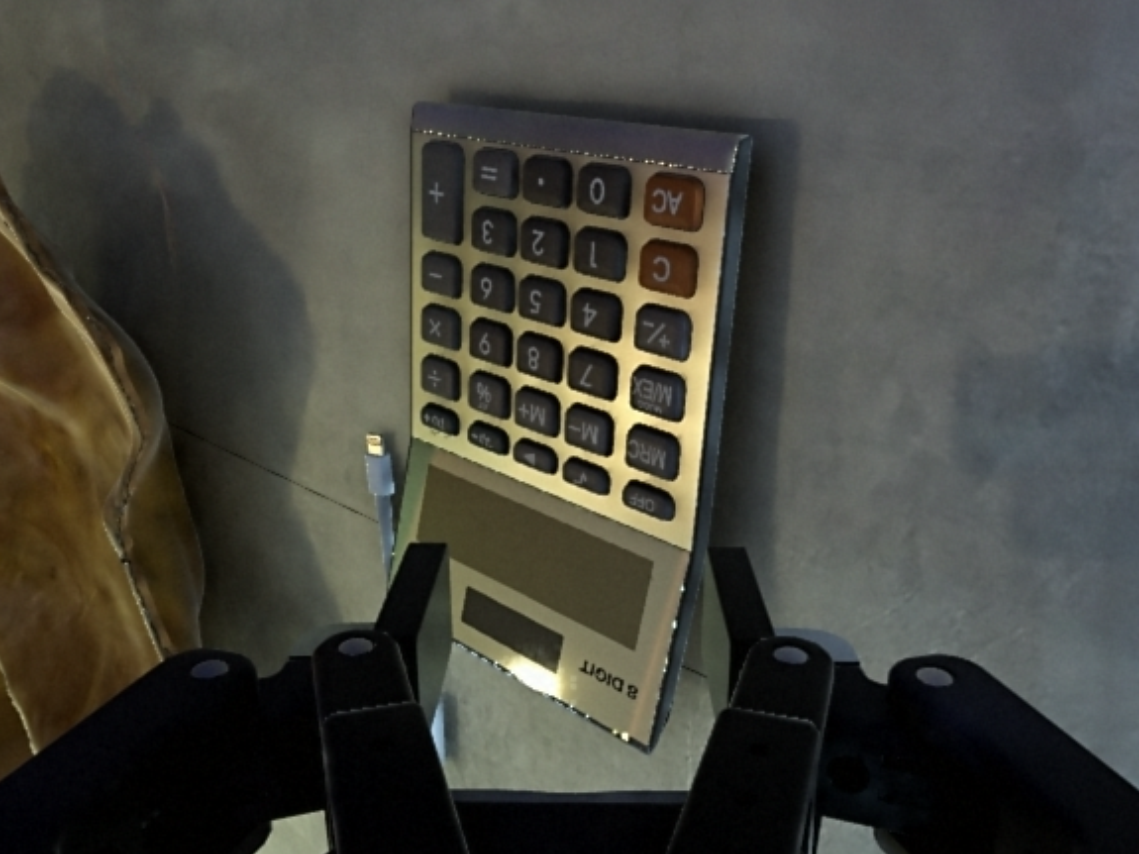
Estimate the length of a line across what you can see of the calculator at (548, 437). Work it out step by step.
Physical span ~ 14.1 cm
Edges: (522, 683), (583, 117)
Span in pixels = sqrt((583 - 522)**2 + (683 - 117)**2) = 569 px
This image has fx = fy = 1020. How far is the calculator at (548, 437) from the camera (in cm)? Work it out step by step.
Depth = focal length * physical span / span in pixels = 1020 * 14.1 / 569 = 25.3 cm
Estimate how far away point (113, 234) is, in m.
0.41
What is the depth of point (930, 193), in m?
0.19
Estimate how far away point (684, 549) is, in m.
0.23
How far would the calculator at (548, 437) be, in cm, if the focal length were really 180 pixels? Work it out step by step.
Depth = focal length * physical span / span in pixels = 180 * 14.1 / 569 = 4.5 cm
